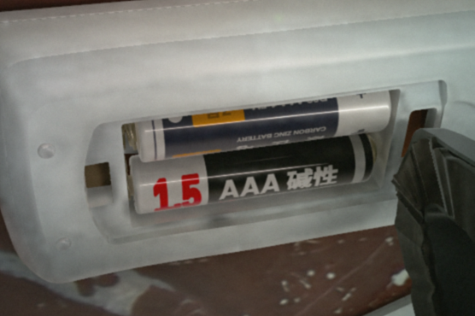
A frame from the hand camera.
In the pointing direction, the distance still to close between the jaws and the point at [173, 301] is 1.4cm.
The gap from the gripper tips to the point at [343, 295] is around 7.6cm.
In the gripper's forward direction, the gap from the tips to the point at [367, 303] measures 2.4cm.
Centering the tool tip on the point at [367, 303] calls for a sideways translation of 4.7cm right.
Taken left-right from the claw, the point at [173, 301] is located 0.3cm left.
